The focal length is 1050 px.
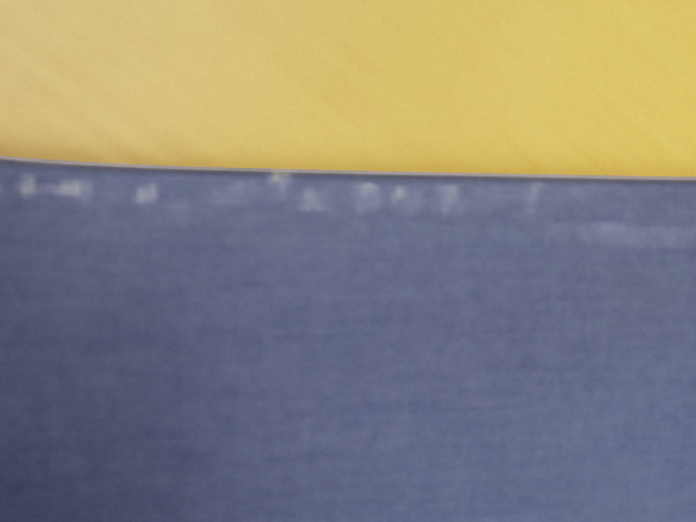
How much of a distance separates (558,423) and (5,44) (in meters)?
0.126

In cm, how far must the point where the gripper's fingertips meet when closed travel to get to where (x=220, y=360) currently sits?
6.5

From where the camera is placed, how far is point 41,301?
0.178m

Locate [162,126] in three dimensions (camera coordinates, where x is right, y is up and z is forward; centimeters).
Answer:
(-3.4, 2.5, 19.2)

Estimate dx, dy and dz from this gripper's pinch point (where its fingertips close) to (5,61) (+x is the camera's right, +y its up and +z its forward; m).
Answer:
(0.015, 0.025, 0.022)

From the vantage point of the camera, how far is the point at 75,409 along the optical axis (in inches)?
7.18

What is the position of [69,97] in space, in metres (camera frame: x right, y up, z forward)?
(-0.049, 0.029, 0.187)

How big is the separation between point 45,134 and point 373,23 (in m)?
0.065

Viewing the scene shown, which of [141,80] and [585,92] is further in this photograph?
[585,92]

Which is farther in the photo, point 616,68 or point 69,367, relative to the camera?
point 616,68

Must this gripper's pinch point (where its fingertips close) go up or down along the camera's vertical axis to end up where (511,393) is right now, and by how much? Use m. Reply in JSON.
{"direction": "down", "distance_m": 0.036}

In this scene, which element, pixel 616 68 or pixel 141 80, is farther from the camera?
pixel 616 68

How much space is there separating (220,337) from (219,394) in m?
0.010

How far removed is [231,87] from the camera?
195 millimetres

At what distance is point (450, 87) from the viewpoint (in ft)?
0.676

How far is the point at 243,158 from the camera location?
0.643ft

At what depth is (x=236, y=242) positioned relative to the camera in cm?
19.0

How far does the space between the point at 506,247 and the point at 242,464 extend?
6.5 centimetres

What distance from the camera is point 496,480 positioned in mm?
205

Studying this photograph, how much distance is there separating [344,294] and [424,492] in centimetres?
4.2

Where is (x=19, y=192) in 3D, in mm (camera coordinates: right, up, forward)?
(-55, 11, 176)

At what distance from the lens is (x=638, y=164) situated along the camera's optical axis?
0.218m

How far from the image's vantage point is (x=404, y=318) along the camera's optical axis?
0.651ft
